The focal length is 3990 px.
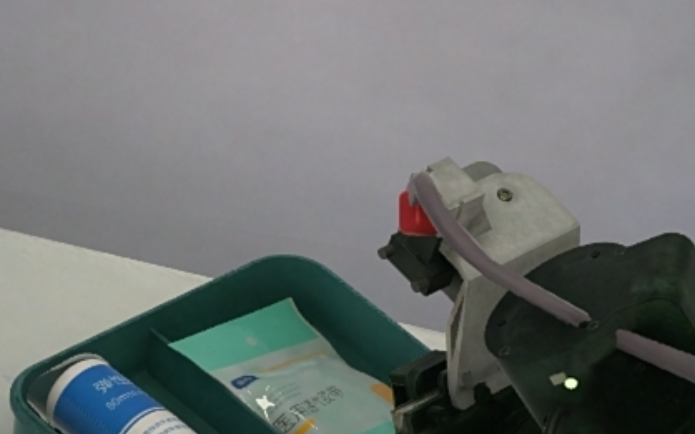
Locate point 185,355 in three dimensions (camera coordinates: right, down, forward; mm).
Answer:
(-62, 53, 1537)

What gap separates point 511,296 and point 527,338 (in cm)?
2.9

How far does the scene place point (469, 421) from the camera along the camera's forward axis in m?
1.377

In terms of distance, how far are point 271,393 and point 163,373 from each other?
2.06 inches

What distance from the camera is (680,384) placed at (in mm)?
1281

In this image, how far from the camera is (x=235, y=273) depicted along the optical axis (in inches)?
61.99

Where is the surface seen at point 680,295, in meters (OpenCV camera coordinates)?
(0.106, 0.025, 1.265)

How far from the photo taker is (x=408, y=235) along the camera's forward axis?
1.370 m

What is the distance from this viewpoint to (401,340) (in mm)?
1559

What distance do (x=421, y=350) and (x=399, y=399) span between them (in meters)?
0.154

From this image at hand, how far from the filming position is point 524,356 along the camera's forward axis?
4.182ft

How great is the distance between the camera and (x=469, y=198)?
4.412 feet

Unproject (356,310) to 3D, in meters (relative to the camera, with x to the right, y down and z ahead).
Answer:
(0.004, 0.037, 1.575)

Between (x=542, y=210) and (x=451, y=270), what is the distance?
0.041 meters

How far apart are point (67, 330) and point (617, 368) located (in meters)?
0.411

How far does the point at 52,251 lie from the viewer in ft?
5.480

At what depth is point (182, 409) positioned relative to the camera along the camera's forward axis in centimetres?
155.3
